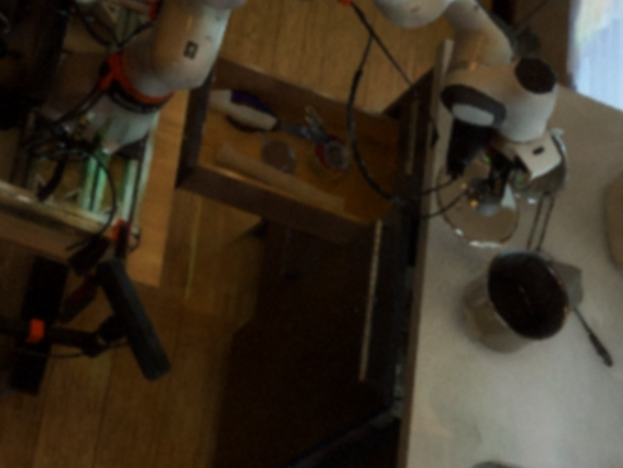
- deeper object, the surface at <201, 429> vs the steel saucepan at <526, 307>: the surface at <201, 429>
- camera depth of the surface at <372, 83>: 13.8ft
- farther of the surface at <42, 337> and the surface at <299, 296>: the surface at <299, 296>
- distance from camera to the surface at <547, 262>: 9.4ft
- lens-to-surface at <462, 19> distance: 8.3ft
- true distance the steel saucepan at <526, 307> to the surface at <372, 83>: 4.6ft
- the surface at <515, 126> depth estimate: 8.3ft
